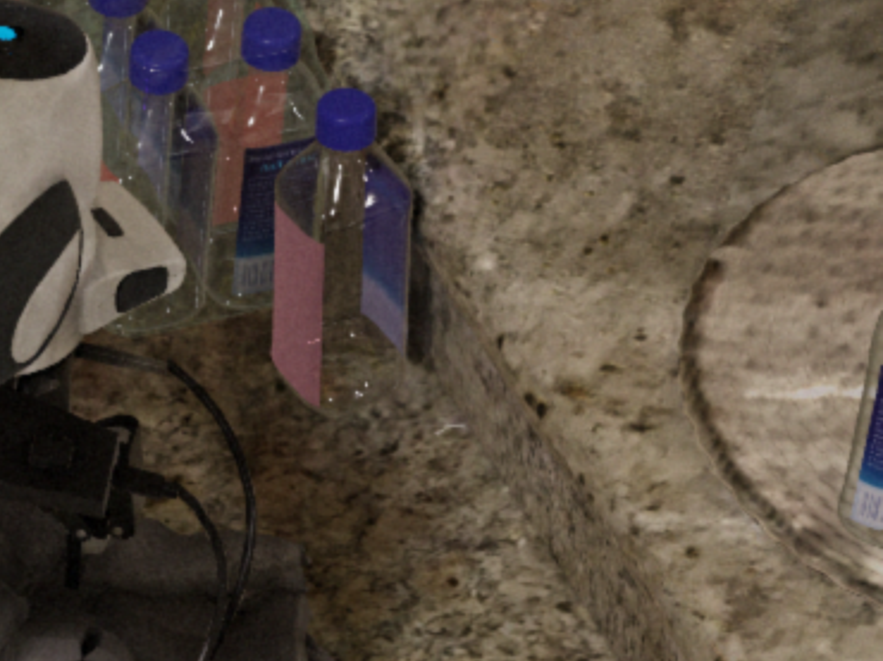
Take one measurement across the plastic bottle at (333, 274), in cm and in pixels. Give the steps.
Actual size ≈ 7.0 cm
Opposite edges: (274, 274), (409, 276)
Apparent size = √((409 - 274)² + (276 - 274)²) = 135 px
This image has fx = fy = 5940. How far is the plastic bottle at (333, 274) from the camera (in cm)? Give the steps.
Depth = focal length · actual size / apparent size = 5940 · 7.0 / 135 = 308.0 cm
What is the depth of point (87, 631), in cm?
290.5
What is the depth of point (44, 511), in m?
2.854
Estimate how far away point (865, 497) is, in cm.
287.7
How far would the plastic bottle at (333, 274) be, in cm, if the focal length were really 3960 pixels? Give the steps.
Depth = focal length · actual size / apparent size = 3960 · 7.0 / 135 = 205.3 cm
